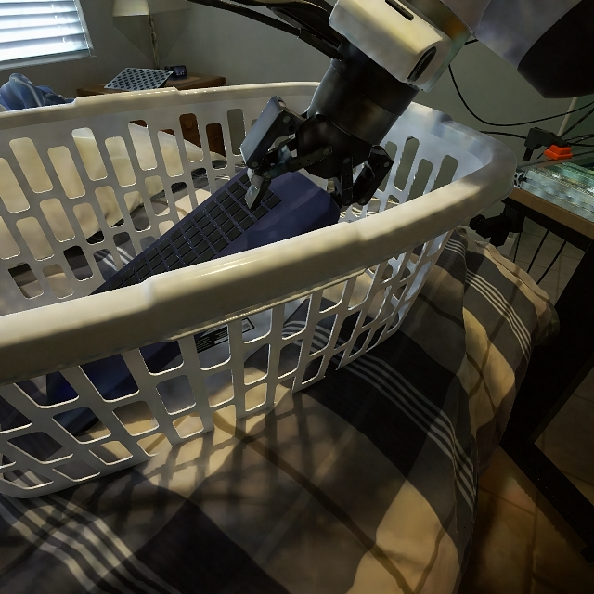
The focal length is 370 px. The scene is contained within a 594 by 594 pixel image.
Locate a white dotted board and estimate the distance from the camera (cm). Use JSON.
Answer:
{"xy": [139, 80], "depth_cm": 187.8}

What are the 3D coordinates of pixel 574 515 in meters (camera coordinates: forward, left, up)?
(0.854, -0.641, -0.506)

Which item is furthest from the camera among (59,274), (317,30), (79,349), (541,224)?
(541,224)

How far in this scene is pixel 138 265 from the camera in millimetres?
460

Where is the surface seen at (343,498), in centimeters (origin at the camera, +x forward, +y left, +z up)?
(34.5, -4.4, -18.9)

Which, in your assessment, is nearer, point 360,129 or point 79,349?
point 79,349

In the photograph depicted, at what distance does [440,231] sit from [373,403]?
21.8 cm

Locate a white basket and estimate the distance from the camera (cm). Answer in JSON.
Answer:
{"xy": [293, 270], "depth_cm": 20.8}

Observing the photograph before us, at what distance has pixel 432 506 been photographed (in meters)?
0.392

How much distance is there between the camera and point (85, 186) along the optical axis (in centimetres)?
48.5

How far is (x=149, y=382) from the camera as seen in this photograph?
0.838 feet

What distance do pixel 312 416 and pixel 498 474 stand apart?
918 millimetres

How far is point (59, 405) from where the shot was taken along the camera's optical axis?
235 mm

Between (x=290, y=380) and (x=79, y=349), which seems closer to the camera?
(x=79, y=349)

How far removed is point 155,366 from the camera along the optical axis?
0.375m

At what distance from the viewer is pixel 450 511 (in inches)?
16.09

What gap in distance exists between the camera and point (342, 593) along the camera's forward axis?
31.0 centimetres

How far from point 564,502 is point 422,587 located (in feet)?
2.460

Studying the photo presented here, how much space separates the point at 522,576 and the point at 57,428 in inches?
41.72
